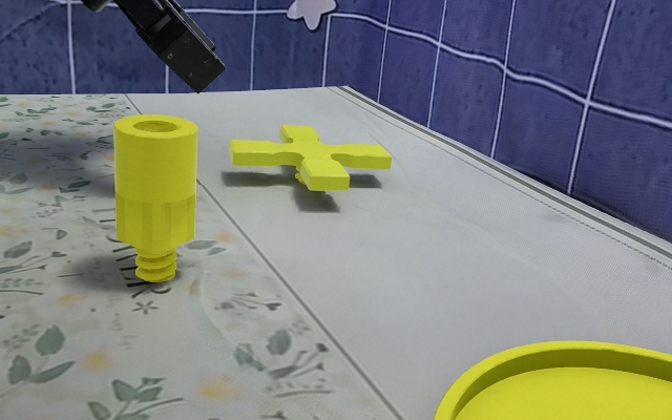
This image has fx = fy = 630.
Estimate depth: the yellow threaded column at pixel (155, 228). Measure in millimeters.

321

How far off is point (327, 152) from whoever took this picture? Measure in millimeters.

504

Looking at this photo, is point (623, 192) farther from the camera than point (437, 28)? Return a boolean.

False

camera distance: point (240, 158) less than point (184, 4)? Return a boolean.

True

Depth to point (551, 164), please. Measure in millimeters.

560

